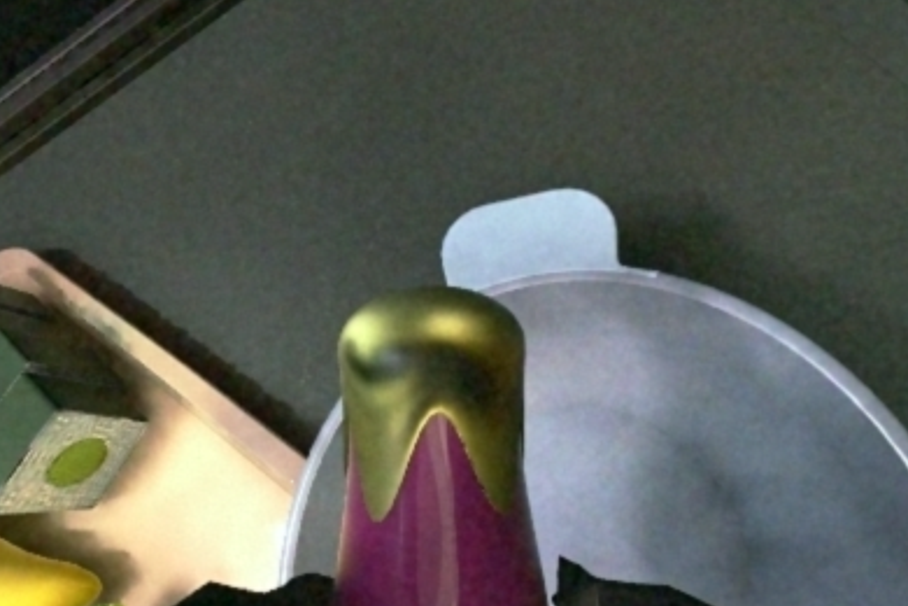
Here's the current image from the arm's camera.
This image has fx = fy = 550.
Am I, at my fingertips, closer than 8.5cm to the sushi roll?
A. Yes
B. No
B.
